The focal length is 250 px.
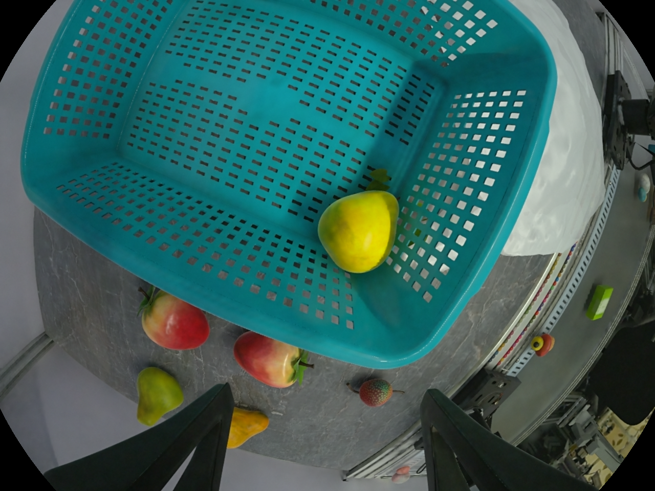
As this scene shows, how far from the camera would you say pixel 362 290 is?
193 millimetres

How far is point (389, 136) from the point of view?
20.1cm

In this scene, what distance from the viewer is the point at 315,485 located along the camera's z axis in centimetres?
36.4

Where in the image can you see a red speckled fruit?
(374,387)

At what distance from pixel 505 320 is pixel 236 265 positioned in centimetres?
34.5

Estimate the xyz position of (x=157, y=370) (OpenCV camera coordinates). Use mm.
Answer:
(-227, 167, 255)

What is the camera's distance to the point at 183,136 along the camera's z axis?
0.188 m

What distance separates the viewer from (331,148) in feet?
0.661

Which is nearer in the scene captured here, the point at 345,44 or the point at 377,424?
the point at 345,44

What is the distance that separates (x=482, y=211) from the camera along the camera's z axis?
13.2 centimetres

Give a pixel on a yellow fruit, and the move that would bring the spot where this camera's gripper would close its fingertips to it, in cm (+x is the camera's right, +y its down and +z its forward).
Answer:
[362,245], offset (2.3, -6.3, 8.2)

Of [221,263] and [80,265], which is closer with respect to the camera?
[221,263]

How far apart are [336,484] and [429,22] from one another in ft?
2.457

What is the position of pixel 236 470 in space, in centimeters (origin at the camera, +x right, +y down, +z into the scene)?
(-17.6, 43.6, 32.9)

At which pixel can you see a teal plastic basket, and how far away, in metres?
[498, 62], 0.125 metres

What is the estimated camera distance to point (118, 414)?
11.28 inches

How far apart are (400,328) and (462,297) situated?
0.047 metres

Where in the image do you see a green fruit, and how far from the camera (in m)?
[155,397], 0.228 m

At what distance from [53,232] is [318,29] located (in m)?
0.417

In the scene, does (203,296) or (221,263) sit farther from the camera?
(221,263)

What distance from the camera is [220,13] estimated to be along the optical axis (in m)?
0.153
